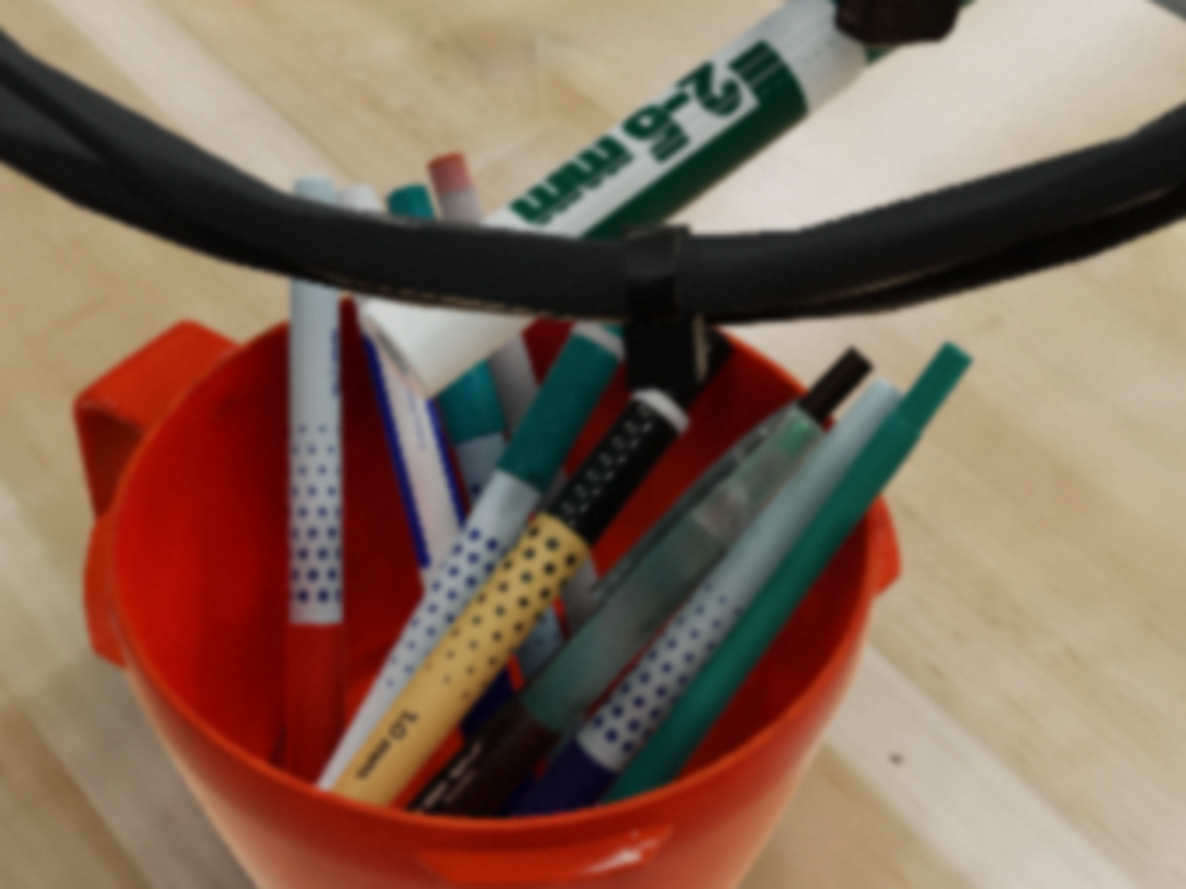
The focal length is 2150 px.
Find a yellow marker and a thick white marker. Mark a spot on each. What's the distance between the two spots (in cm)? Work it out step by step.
Yellow marker: pixel (495, 631), depth ~ 39.9 cm
Thick white marker: pixel (799, 50), depth ~ 33.9 cm
Offset across the image ~ 11.0 cm
Depth offset = 39.9 - 33.9 = 6.0 cm
Straight-line distance = sqrt(offset across the image**2 + depth offset**2) = sqrt(11.0**2 + 6.0**2) = 12.5 cm
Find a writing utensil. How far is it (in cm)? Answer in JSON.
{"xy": [589, 659], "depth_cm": 39.4}
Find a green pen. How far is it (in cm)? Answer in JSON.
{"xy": [799, 579], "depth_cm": 38.6}
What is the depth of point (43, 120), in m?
0.15
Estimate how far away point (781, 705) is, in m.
0.43
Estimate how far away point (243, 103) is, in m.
0.63
